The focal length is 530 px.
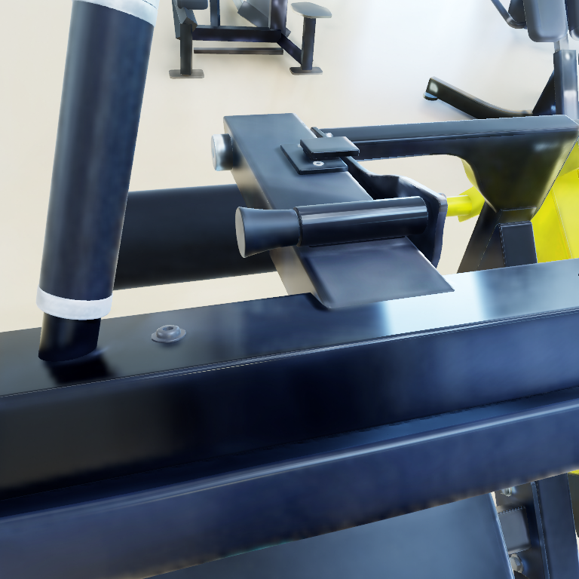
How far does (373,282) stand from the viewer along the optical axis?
308 mm

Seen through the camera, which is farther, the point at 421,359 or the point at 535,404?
the point at 535,404

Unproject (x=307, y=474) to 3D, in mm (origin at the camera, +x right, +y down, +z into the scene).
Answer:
(8, 85, 241)

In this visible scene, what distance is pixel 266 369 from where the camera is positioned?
0.234 meters

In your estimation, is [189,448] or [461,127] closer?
[189,448]

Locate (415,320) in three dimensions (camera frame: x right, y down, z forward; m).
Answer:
(0.063, 0.015, 0.265)

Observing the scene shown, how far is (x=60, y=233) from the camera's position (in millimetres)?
219

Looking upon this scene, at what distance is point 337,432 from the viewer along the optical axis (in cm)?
25.6

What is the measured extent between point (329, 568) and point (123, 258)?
0.474 meters

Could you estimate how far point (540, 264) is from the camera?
347 millimetres

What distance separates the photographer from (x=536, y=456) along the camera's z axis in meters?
0.279

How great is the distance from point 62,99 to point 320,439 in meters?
0.188

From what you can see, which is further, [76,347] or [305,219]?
[305,219]

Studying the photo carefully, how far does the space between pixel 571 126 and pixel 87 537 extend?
2.106 ft

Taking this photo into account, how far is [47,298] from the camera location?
227 mm

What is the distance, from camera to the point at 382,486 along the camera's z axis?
25.6cm

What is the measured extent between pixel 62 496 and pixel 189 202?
0.586 m
